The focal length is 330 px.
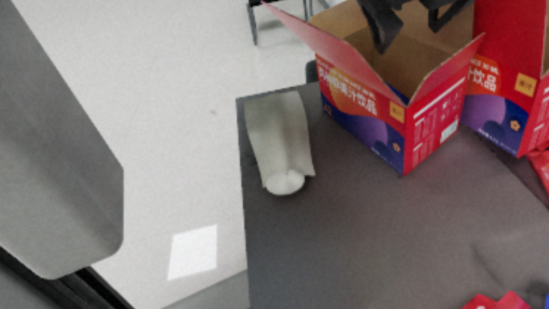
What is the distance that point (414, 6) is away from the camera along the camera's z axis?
49.2 cm

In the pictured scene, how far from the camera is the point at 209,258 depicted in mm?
1360

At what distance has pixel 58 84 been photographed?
0.407 m

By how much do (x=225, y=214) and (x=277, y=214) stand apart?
3.446ft

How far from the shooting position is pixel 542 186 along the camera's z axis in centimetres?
43.0

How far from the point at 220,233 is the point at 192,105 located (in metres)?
1.074

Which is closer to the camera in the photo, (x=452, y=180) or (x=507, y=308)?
(x=507, y=308)

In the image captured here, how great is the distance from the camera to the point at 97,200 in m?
0.399

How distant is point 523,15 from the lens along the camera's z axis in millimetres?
343

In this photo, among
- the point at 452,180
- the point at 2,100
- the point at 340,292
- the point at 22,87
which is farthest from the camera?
the point at 452,180

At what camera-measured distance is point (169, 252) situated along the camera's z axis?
141.9cm

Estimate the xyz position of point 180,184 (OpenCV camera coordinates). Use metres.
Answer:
(-0.448, 0.142, 1.699)

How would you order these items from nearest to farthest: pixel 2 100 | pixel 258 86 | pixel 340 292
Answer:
pixel 2 100, pixel 340 292, pixel 258 86

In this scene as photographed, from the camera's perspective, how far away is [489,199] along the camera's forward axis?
43.4 cm

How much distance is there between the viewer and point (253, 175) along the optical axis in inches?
21.92

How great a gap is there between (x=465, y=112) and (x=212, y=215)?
1.197 metres

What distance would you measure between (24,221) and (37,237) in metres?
0.025

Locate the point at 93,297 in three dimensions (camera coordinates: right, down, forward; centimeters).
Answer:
(-27.8, 22.2, 57.3)

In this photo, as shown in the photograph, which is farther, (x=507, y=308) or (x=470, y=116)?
(x=470, y=116)

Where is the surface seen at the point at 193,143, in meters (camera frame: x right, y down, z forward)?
(-0.441, -0.067, 1.925)

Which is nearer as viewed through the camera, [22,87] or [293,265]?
[22,87]

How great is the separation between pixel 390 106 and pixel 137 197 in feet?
4.951

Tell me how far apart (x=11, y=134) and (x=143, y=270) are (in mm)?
1205
